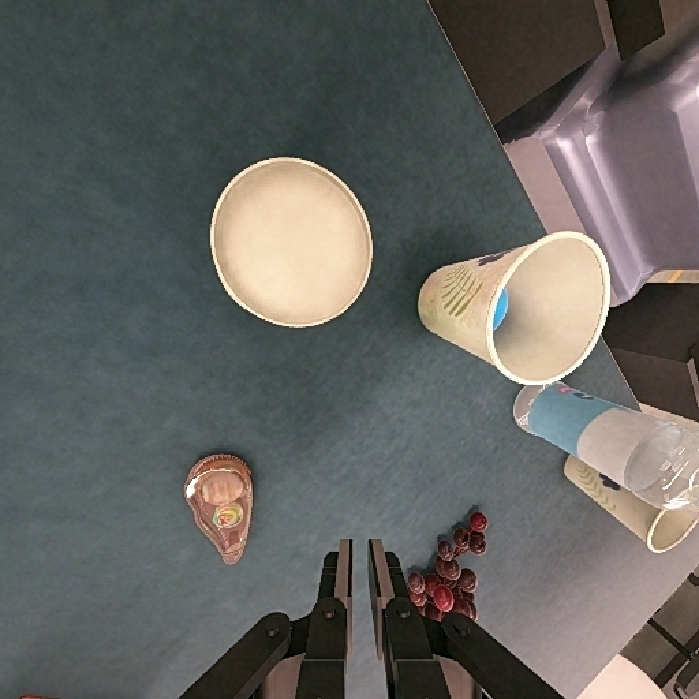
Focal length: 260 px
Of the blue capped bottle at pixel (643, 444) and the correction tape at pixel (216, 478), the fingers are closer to the correction tape.
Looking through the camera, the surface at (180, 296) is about 152 millimeters away.
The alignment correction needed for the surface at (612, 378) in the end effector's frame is 284 millimeters right and 88 millimeters up.
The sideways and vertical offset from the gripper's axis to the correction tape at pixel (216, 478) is 93 millimeters left and 26 millimeters up.
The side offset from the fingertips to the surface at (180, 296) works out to 104 millimeters left.
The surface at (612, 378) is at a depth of 287 millimeters.
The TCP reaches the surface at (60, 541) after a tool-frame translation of 193 millimeters left, 13 millimeters down and 42 millimeters forward.
